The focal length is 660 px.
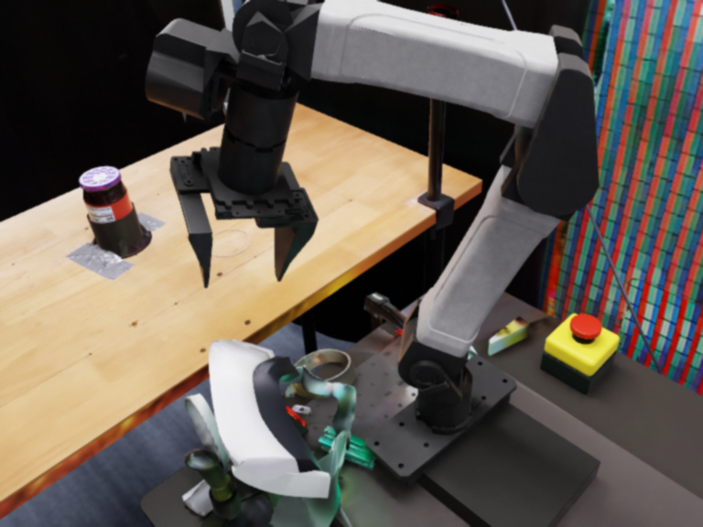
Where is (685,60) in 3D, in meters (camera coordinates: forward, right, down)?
(1.157, 0.586, -0.356)

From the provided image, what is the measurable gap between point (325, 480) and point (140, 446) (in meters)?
1.401

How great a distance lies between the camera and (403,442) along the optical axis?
2.479 feet

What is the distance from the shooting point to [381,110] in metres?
1.512

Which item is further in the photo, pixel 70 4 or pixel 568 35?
pixel 70 4

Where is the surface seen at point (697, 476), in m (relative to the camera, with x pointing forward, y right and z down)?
(0.778, 0.409, 0.251)

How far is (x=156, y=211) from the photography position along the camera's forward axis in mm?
1247

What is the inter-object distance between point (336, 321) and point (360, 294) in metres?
0.155

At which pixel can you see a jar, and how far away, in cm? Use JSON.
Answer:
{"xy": [111, 202], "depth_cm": 108.8}

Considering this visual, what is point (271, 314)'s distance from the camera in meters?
1.008

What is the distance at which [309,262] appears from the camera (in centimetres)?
110.4

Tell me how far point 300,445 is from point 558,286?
1.127 metres

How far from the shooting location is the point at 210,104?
565mm

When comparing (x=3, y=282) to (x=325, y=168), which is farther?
(x=325, y=168)

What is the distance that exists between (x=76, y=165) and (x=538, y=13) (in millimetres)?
1110

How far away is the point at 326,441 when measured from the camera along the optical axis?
796 millimetres

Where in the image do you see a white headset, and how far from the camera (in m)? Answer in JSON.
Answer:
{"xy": [248, 397], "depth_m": 0.624}

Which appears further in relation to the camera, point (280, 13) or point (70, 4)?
point (70, 4)

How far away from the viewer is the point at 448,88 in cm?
51.0
